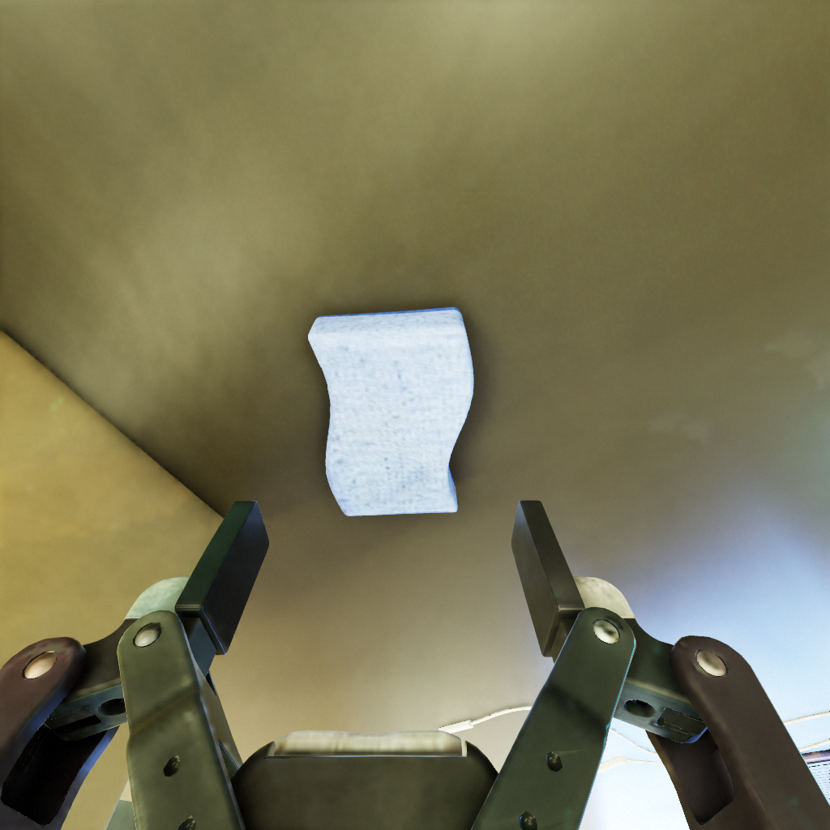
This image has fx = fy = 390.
The left/right gap between the gripper fingers and the spot at (x=502, y=392) measures 5 centimeters right.
From where the picture was taken, the spot at (x=575, y=370) is about 19 centimeters away.
Lining my fingers up with the spot at (x=575, y=370) takes a sideways move of 9 centimeters right.
Looking down the gripper's axis, the fingertips are behind the spot at (x=502, y=392) by 7 centimeters.
The left/right displacement of the spot at (x=827, y=263) relative to the tool tip is 18 centimeters right.
Along where the gripper points, the separation between its tips and the spot at (x=827, y=263) is 6 centimeters.
